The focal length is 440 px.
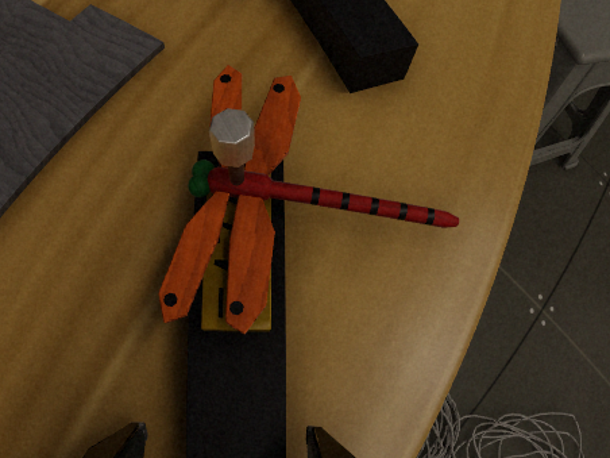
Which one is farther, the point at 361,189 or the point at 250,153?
the point at 361,189

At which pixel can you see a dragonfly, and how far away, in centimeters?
(255, 243), 11.1 centimeters

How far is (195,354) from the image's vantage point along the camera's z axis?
11.0cm

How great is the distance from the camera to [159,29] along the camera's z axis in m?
0.175

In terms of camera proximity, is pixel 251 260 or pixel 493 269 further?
pixel 493 269

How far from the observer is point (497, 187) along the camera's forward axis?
0.162 m

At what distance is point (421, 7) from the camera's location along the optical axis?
193 millimetres

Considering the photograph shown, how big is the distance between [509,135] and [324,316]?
0.360 feet

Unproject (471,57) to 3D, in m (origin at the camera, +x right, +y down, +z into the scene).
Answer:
(0.078, -0.079, 0.185)

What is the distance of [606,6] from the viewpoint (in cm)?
70.0

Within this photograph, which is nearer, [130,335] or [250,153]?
[250,153]

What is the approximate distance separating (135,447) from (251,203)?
0.069m

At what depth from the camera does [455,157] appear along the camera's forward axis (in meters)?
0.165

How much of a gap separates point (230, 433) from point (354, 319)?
2.17 inches

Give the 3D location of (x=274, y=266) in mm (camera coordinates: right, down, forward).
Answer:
(-8, 10, 120)

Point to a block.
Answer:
(355,18)

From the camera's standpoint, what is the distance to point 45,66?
6.25 inches

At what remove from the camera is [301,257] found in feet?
0.477
